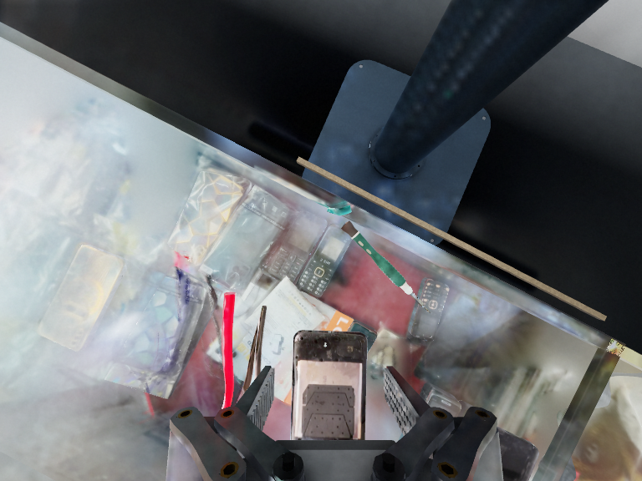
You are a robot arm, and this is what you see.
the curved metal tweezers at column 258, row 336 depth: 8.2 in
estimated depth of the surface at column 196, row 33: 39.3 in
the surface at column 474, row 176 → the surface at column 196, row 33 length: 57.8 in
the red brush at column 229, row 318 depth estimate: 8.1 in
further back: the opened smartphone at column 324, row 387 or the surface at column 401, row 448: the opened smartphone at column 324, row 387
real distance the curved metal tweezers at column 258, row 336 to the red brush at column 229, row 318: 1.3 in
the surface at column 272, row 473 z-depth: 2.8 in
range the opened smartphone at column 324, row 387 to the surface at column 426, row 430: 5.3 in
